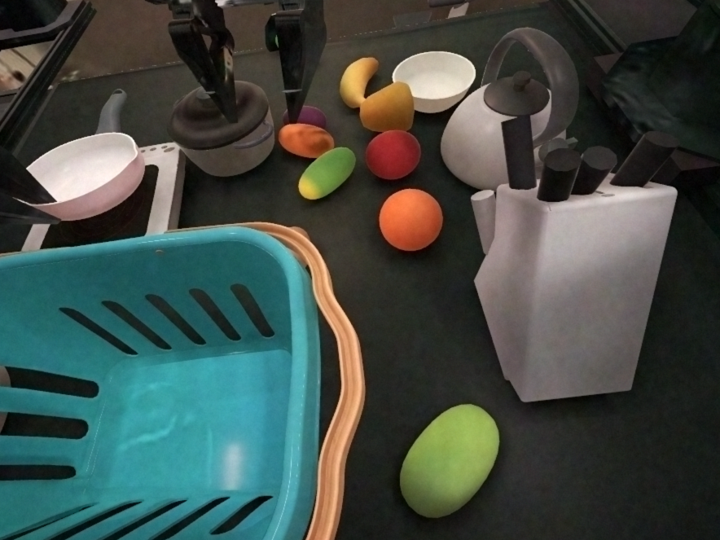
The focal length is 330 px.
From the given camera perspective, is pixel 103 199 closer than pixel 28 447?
No

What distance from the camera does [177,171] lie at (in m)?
0.376

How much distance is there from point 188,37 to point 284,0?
77mm

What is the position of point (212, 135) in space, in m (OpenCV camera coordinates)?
(-0.157, -0.140, 0.352)

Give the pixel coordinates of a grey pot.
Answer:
[241, 150]

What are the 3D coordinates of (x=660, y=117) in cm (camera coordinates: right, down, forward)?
(29.2, -14.7, 33.6)

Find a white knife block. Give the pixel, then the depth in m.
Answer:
(550, 323), 0.204 m

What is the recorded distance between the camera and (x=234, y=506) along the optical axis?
0.655 ft

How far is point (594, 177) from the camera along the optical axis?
171 mm

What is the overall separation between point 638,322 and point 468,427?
12.2 centimetres

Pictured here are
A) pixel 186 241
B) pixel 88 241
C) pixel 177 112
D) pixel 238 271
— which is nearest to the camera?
pixel 186 241

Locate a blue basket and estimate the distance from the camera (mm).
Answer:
[192,401], 273 mm

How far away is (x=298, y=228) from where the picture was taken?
12.59 inches

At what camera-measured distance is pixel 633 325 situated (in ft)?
0.676

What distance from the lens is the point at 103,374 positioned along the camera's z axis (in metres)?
0.284

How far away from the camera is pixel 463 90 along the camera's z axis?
401 mm

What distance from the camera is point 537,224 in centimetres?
18.5

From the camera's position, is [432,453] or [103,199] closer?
[432,453]

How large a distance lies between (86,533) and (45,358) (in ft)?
0.446

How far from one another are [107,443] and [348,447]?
0.797 ft
